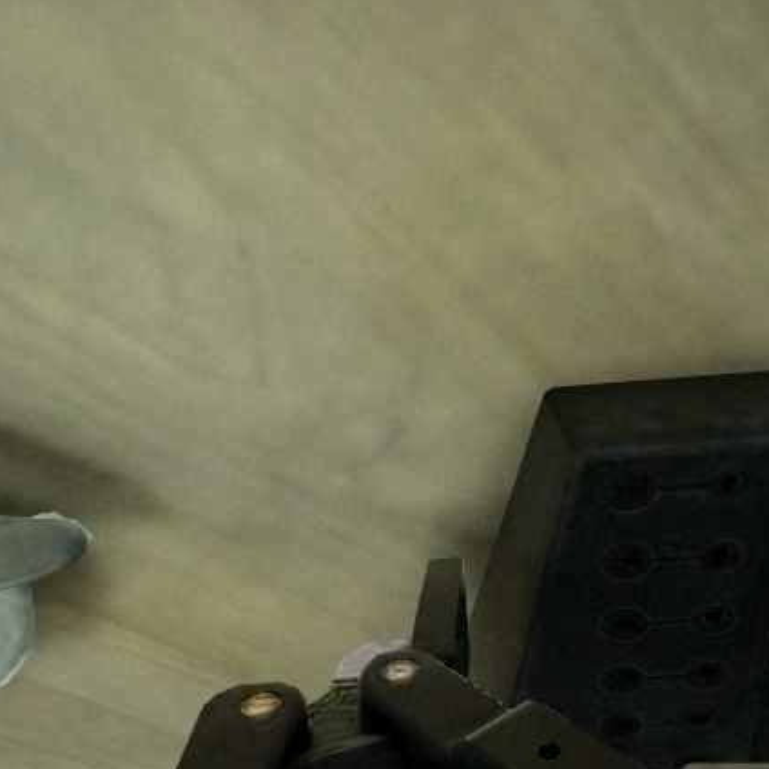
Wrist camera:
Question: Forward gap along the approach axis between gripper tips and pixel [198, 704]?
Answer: Around 1.3 in

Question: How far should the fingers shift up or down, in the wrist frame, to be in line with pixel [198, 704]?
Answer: Down by 2.4 in

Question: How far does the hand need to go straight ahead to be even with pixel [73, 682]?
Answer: Around 1.0 in

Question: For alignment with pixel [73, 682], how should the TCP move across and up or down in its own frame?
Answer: Left by 5.8 in / down by 1.9 in

